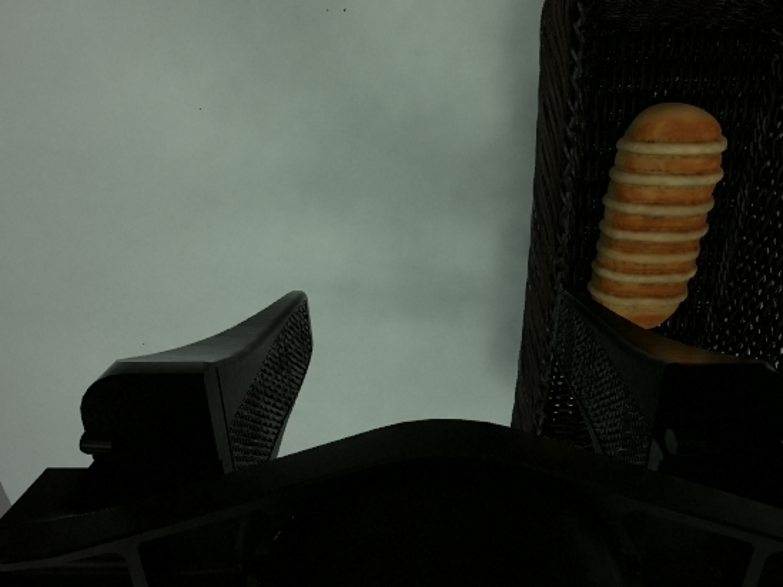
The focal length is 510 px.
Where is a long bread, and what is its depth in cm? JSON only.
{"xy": [669, 178], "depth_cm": 29.1}
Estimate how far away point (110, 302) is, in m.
0.38
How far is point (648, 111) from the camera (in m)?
0.30
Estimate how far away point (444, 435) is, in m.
0.07
